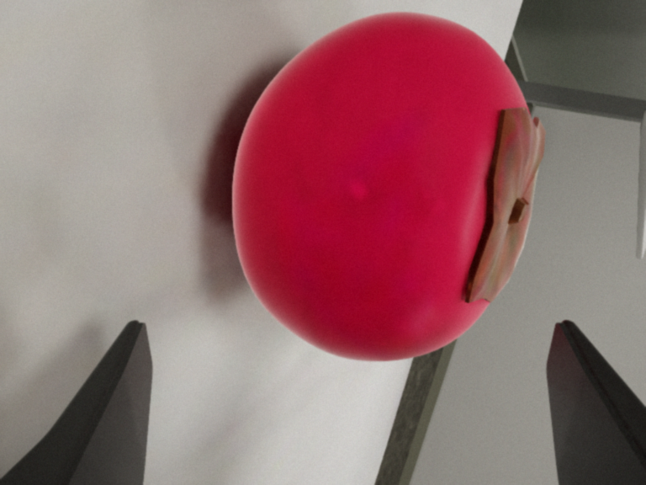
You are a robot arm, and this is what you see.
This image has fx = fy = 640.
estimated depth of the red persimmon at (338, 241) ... 120 millimetres
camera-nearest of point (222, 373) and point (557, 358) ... point (557, 358)
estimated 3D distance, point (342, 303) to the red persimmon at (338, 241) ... 14 millimetres
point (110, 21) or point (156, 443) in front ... point (110, 21)
